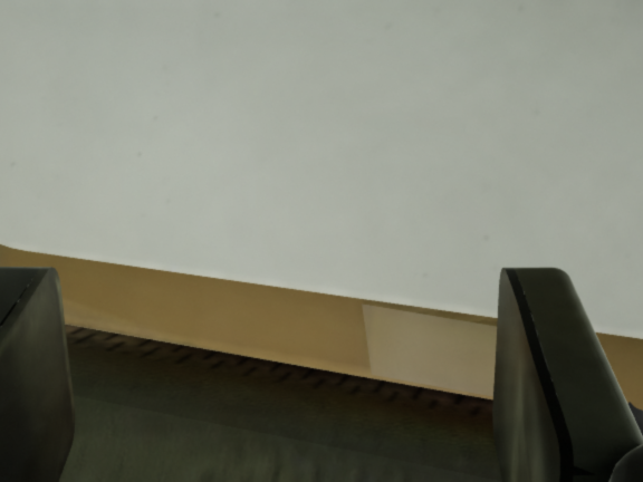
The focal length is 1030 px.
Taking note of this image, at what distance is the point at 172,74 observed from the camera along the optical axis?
33.1 centimetres

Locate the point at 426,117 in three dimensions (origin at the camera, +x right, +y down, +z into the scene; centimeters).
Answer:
(3.2, -3.7, 30.7)

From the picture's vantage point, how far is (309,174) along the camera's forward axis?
322 millimetres

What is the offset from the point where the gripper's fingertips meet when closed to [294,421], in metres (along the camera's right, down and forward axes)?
(-0.007, 0.061, 0.295)

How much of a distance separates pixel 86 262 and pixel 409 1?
0.562ft

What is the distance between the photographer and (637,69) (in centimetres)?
28.6

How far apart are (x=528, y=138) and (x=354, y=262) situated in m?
0.066

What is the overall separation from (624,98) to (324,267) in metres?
0.104

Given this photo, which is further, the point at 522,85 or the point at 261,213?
the point at 261,213

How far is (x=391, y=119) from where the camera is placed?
31.1 centimetres

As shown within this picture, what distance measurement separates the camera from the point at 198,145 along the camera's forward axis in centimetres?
33.3

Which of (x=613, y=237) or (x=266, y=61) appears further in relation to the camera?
(x=266, y=61)

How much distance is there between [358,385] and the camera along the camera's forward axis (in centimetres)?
45.6

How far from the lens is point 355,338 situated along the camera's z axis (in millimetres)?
370

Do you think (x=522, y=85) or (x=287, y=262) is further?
(x=287, y=262)

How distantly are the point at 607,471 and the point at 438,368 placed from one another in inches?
11.30

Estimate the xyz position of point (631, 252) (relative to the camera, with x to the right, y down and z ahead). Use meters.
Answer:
(0.089, 0.003, 0.294)

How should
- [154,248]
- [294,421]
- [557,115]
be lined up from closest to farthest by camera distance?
[557,115] < [154,248] < [294,421]

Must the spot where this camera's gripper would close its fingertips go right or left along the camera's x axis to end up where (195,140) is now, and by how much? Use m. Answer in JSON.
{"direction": "left", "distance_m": 0.036}

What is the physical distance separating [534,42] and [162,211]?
131 mm

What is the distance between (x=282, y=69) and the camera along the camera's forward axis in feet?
1.047

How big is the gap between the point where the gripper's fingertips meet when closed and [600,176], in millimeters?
198

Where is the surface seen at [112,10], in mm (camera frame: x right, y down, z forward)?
(-68, -74, 335)

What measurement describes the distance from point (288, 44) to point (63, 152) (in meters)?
0.089

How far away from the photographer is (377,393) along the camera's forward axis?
1.470 feet

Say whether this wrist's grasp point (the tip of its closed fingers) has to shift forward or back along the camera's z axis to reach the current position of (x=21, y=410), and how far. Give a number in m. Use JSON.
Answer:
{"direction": "back", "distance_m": 0.019}

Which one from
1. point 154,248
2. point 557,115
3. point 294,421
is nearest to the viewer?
point 557,115
